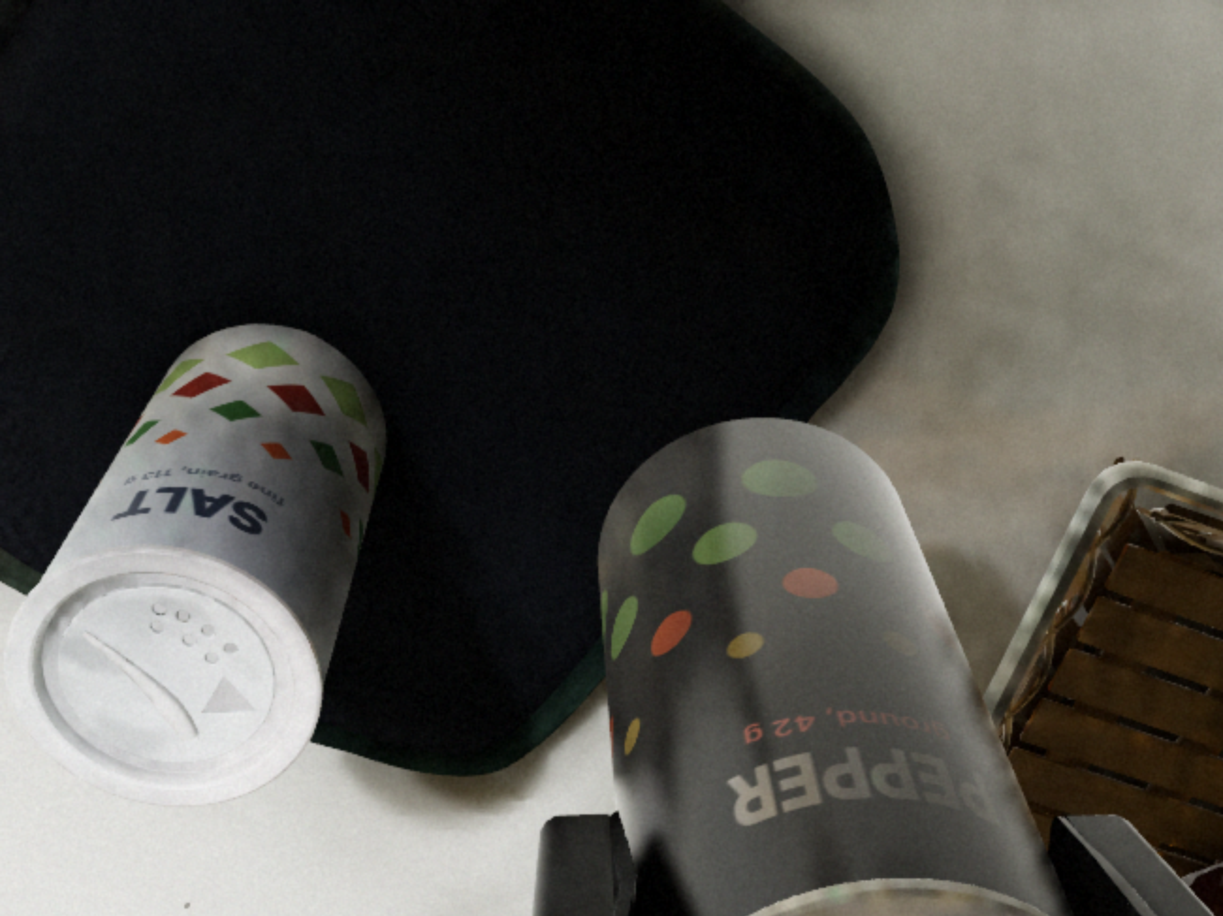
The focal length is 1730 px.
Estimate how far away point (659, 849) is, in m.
0.15
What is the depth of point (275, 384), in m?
0.28
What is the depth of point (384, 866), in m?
0.38
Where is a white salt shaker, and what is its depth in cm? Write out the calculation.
Position in the image: (202, 647)
Edge pixels: (94, 492), (334, 643)
Span in pixels = sqrt((334 - 94)**2 + (643 - 492)**2) = 284 px
Real span ~ 4.1 cm
Depth = focal length * real span / span in pixels = 1730 * 4.1 / 284 = 25.0 cm
